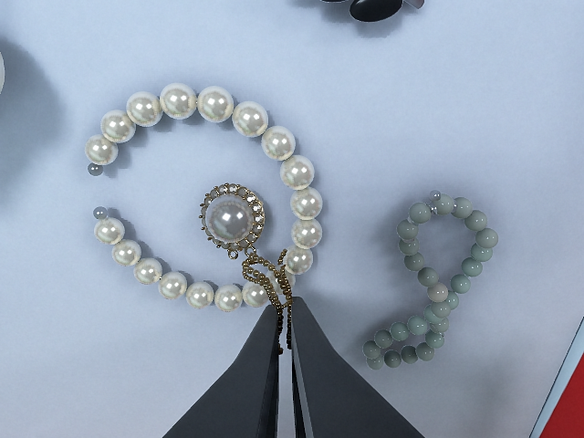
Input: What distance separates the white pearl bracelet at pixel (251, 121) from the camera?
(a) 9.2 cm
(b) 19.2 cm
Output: a
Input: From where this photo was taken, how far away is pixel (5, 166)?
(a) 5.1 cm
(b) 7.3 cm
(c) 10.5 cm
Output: c
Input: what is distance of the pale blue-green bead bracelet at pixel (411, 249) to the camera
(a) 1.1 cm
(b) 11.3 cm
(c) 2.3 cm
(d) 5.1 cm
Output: b
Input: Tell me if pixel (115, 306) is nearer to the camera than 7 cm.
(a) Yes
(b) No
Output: b
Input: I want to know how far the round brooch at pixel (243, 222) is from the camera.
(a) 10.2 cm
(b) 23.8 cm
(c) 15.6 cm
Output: a
